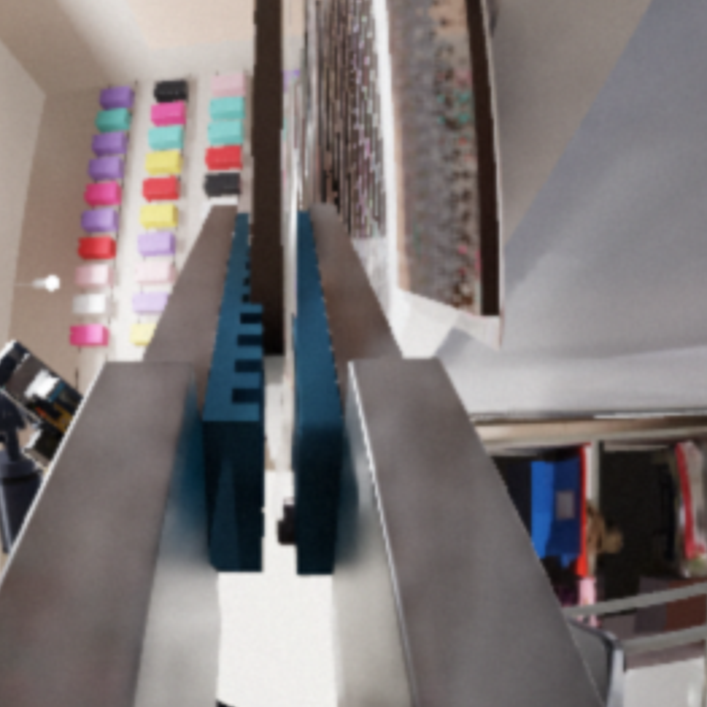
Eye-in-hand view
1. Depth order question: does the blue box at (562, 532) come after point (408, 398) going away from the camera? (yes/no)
Yes.
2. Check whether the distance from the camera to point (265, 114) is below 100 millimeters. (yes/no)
Yes.
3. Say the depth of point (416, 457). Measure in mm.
30 millimeters.
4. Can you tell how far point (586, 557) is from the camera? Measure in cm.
116.3 centimeters.
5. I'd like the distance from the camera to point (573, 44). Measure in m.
0.093 meters.
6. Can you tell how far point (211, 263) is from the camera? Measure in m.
0.063 meters.
